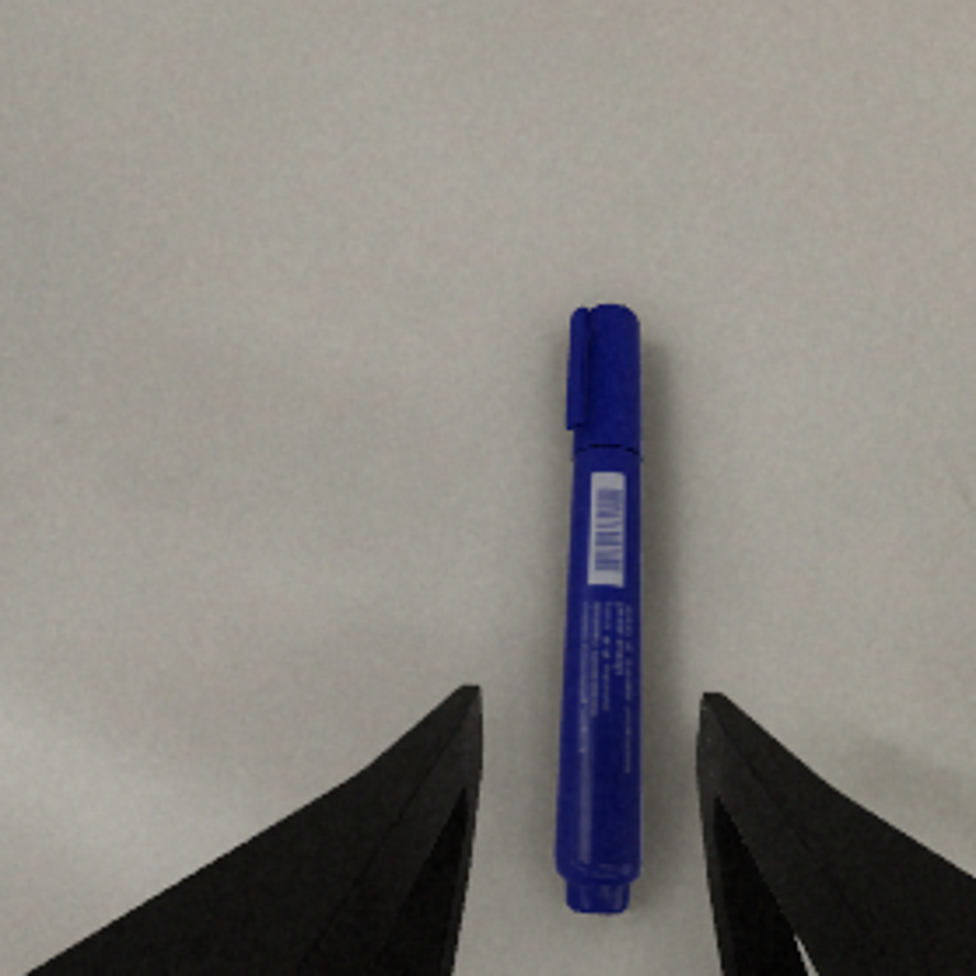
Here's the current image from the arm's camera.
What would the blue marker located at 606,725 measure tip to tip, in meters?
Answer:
I'd put the blue marker located at 606,725 at 0.091 m.
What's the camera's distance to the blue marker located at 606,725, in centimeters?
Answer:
Somewhere near 13.9 cm.
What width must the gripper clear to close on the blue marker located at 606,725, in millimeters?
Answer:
Something like 16 mm.
